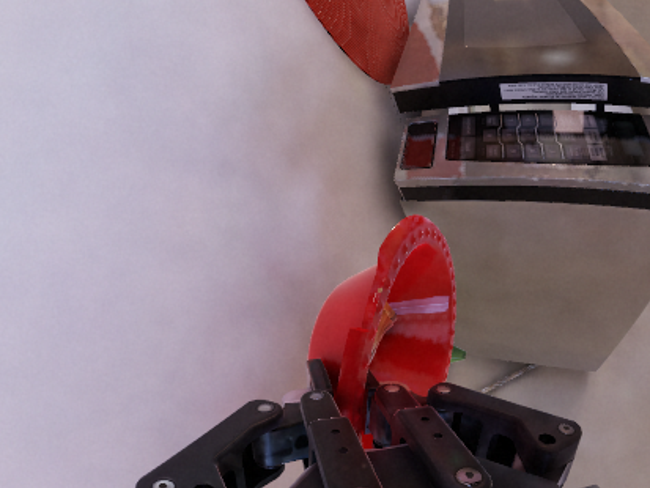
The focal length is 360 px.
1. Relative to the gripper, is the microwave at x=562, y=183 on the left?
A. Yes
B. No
B
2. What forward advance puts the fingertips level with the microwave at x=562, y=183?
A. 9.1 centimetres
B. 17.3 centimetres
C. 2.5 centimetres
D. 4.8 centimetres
D
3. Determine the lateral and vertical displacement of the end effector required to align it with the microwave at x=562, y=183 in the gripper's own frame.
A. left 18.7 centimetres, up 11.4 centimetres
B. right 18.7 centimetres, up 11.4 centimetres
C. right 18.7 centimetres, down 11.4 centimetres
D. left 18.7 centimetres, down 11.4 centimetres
B
